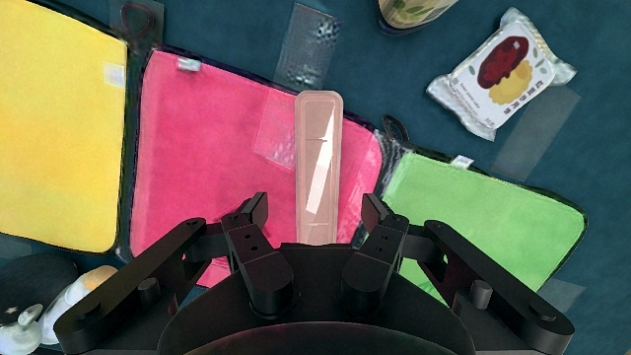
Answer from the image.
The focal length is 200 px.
Input: If you measured from the camera, would the spot at (629,201) or the white snack packet at (520,65) be closer?
Output: The white snack packet at (520,65).
Input: How far is the long pink box at (322,180) away from the clear tape at (306,57)? (in m)
Output: 0.133 m.
Input: Estimate depth: the spot at (476,169). (in m)
Output: 0.247 m.
Input: How far does the clear tape at (306,57) lie from the point of view of this shot? (in m)
Output: 0.214 m.
Input: How far off is the long pink box at (322,180) from whoever took this picture? (in m)
Output: 0.222 m.
Input: Which is the far one, the spot at (395,281) or the spot at (111,101)?
Output: The spot at (111,101).
